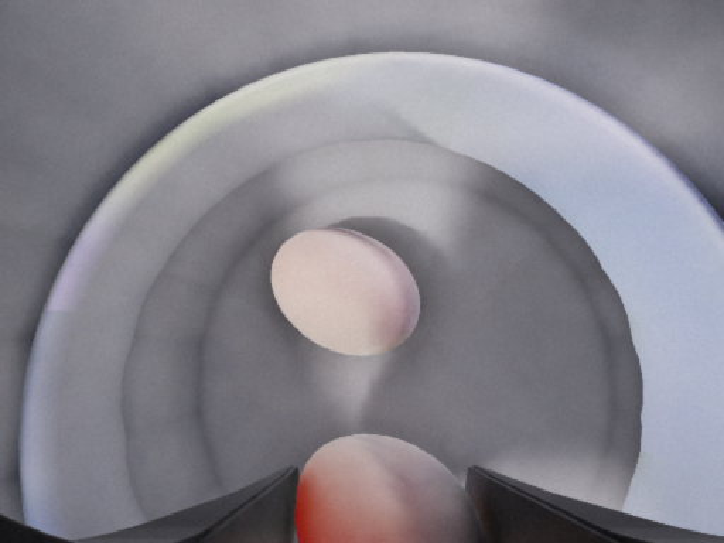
1. Checking: how far is the surface at [514, 113] from my camera right now in inches?
4.8 inches
2. Please estimate how far the white round container at [512, 126] lies from the surface at [313, 177]. Report lengths in inches.
2.9 inches
3. Who's closer to the camera, the white round container at [512, 126] or the surface at [522, 504]?
the surface at [522, 504]
4. For this image, determine the depth of the surface at [313, 177]. Report lengths in inches.
6.2 inches
5. which is deeper the surface at [659, 234] or the surface at [188, 376]
the surface at [188, 376]
